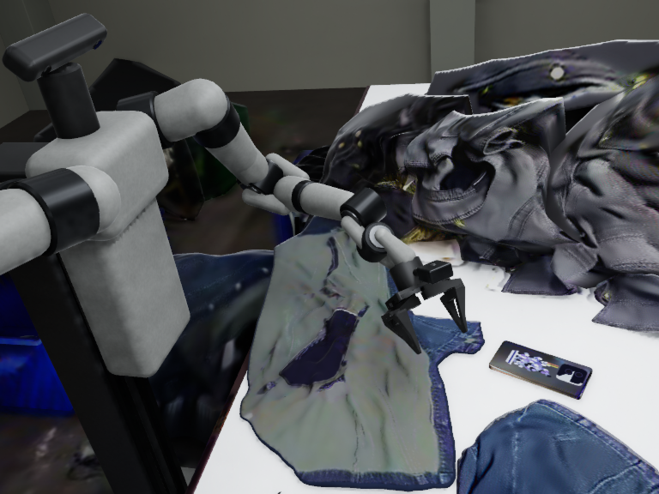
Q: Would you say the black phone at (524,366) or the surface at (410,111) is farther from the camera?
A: the surface at (410,111)
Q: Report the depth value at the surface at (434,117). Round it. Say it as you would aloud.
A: sixty inches
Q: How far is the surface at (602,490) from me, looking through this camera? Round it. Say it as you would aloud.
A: thirty-four inches
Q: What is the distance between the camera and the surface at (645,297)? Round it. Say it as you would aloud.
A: forty-six inches
